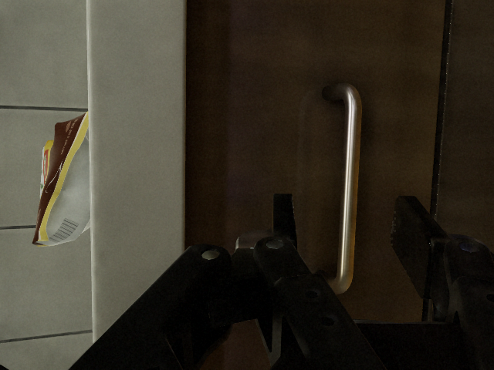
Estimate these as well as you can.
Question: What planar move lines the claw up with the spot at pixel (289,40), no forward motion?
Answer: left 0.018 metres, up 0.061 metres

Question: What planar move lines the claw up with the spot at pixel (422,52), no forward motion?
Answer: right 0.060 metres, up 0.053 metres

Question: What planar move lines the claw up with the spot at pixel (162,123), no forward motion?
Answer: left 0.072 metres, up 0.033 metres

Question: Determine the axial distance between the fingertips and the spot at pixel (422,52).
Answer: ~0.106 metres

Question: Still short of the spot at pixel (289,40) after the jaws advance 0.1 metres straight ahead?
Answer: nope

